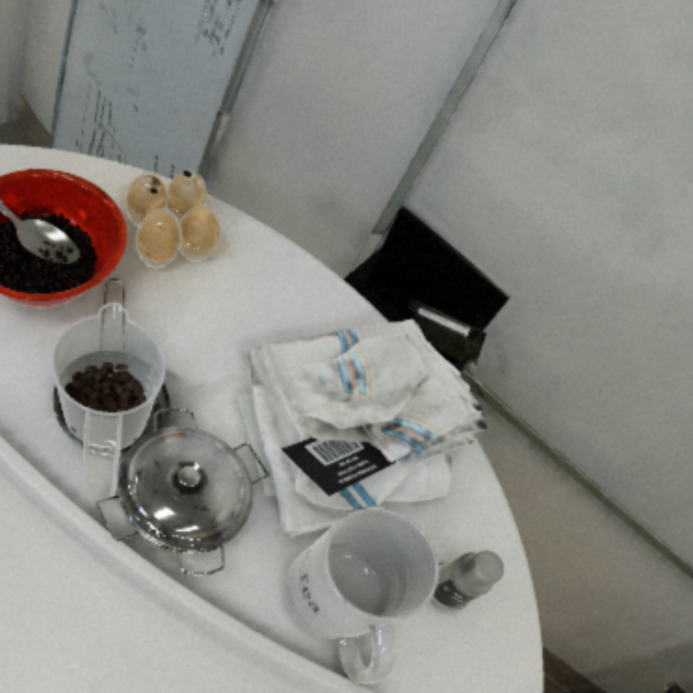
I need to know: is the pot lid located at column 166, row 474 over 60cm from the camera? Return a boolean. False
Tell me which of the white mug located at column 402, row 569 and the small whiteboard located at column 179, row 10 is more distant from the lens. The small whiteboard.
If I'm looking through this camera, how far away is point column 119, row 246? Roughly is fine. Around 49cm.
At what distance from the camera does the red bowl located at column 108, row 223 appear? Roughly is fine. Around 51cm.
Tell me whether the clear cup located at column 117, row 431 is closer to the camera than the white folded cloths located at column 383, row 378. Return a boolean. True
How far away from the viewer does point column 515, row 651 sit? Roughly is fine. Around 45cm.
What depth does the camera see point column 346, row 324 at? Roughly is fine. Around 61cm.
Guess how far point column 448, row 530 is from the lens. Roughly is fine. Around 51cm.
